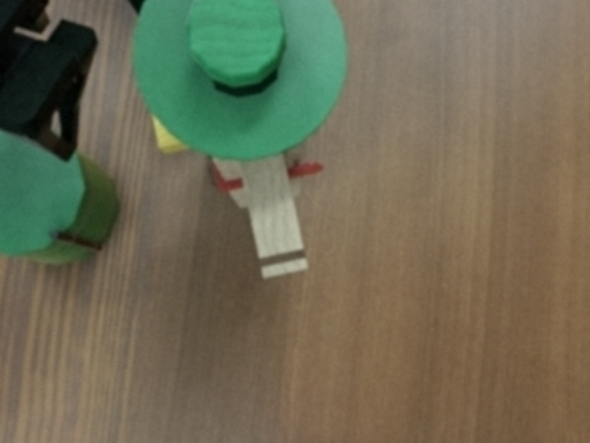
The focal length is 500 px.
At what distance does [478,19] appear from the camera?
43.5cm

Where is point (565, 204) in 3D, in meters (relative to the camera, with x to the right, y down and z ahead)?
(0.222, -0.013, 0.408)

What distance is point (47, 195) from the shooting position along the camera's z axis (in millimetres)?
334

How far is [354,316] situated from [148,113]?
234mm

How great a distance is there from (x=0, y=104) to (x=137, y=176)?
0.183 metres

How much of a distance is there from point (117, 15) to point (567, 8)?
0.380m

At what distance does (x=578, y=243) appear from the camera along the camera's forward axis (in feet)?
1.322

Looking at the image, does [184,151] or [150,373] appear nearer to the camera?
[150,373]

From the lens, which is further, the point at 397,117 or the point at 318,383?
the point at 397,117

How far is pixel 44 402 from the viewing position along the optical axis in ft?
1.241

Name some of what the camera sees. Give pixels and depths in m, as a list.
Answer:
- hat [254,44]: 0.204 m

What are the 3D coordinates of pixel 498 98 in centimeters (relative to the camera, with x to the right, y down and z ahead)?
(17.0, -10.1, 42.3)

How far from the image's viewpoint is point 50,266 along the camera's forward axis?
1.299 ft

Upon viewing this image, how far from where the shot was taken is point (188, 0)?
0.230 metres

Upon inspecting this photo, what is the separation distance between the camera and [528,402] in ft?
1.250

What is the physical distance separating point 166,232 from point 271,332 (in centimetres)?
11.5

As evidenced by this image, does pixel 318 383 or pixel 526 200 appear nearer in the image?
pixel 318 383

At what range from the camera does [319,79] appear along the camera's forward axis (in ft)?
0.745
